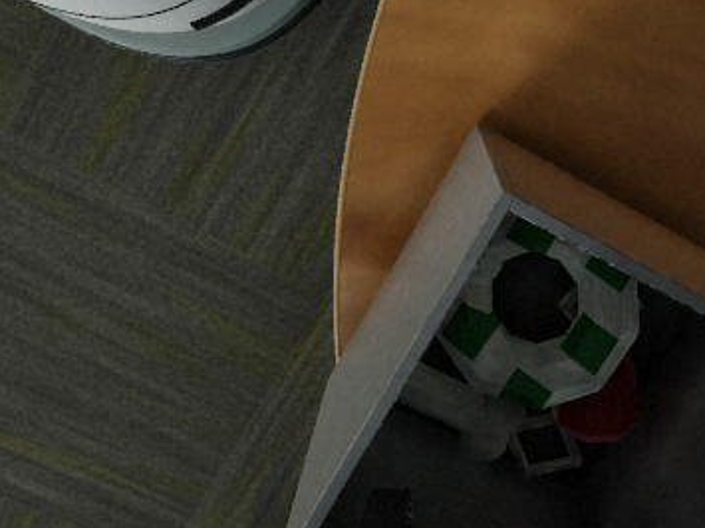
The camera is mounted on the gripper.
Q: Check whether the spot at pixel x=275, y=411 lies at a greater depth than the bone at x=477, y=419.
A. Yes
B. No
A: A
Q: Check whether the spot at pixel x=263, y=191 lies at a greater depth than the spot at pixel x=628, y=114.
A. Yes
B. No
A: A
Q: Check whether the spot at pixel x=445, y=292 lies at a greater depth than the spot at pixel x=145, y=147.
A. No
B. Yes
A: A
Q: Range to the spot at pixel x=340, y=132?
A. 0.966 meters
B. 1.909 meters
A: A
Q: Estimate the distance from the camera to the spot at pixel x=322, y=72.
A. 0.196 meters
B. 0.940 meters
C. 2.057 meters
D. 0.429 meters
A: B
